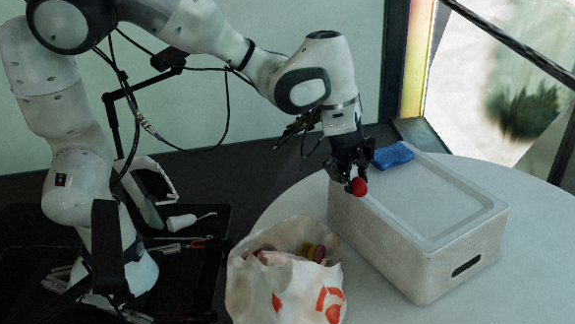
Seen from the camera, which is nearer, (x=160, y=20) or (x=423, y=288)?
(x=160, y=20)

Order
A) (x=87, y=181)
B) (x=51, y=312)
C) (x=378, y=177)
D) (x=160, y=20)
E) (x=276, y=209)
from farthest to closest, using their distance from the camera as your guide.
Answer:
(x=276, y=209), (x=378, y=177), (x=87, y=181), (x=160, y=20), (x=51, y=312)

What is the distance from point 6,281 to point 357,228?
36.94 inches

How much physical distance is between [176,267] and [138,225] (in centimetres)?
22.9

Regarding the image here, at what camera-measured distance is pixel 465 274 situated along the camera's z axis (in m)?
1.01

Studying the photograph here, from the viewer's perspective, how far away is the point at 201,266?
1099mm

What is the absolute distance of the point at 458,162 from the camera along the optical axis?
1.40 metres

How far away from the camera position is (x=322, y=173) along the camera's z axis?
140.6 centimetres

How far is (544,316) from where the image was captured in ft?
3.06

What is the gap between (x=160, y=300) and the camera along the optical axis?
1006 millimetres

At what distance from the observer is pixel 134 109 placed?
734mm

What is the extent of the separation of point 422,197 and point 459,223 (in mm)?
112

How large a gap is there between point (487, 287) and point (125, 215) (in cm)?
84.2

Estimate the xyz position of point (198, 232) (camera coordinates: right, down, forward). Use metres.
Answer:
(-0.257, 0.204, 1.218)

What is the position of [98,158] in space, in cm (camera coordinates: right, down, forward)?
(-36.9, -0.7, 83.1)

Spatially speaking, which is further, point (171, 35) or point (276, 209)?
point (276, 209)

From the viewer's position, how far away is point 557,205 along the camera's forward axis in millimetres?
1206

